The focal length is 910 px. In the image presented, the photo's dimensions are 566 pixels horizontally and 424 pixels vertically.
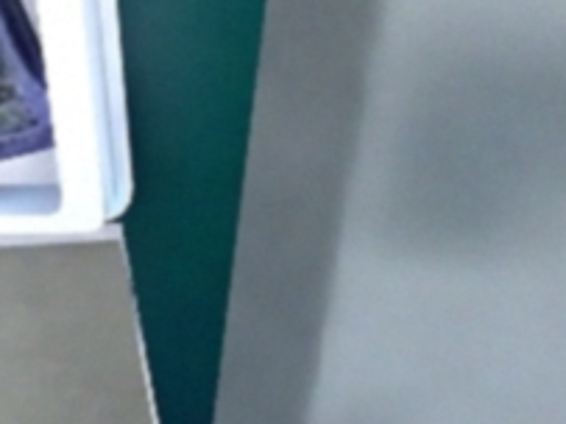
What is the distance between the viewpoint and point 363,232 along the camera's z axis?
1121 millimetres

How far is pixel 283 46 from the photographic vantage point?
0.97 meters

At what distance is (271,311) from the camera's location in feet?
3.91

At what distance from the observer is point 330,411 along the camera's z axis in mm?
1298

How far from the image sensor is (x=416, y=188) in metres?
1.08

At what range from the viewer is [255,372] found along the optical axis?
1.25 meters

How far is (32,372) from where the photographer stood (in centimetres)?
20.4
